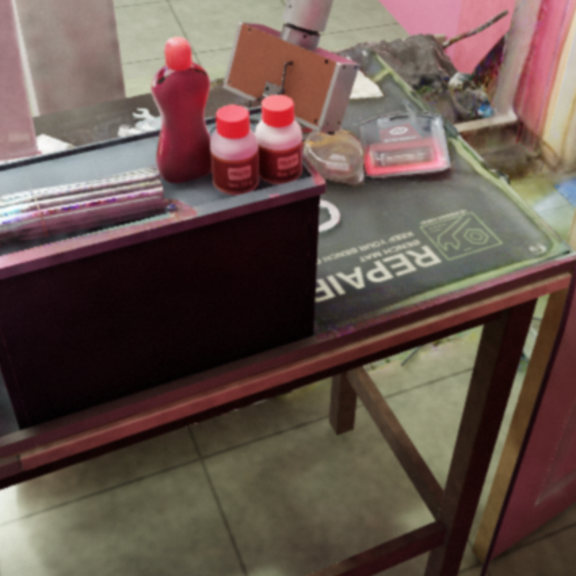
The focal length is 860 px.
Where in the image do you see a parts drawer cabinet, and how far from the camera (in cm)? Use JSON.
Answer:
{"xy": [69, 331], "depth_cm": 74.5}

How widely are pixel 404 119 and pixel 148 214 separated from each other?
22.36 inches

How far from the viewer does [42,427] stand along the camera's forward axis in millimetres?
802

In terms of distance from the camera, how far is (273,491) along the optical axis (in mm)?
1671

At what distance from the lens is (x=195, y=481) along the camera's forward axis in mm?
1685

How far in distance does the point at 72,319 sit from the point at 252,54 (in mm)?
438

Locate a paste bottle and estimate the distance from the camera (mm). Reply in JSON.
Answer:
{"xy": [239, 168], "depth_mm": 713}

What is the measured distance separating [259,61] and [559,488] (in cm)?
96.2

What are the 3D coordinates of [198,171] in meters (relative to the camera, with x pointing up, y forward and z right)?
(0.100, 0.739, -0.077)

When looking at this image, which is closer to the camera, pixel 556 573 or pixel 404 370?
pixel 556 573

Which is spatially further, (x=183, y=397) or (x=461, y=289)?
(x=461, y=289)

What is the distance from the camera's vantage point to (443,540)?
1.383 metres

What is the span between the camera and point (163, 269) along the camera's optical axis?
2.433ft

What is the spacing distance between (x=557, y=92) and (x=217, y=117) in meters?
1.742

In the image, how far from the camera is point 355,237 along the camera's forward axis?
101.5 cm

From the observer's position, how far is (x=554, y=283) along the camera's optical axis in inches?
38.49

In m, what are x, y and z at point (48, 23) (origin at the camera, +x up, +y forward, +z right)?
(0.393, 1.278, -0.357)

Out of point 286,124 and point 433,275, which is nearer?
point 286,124

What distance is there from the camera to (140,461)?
1717 mm
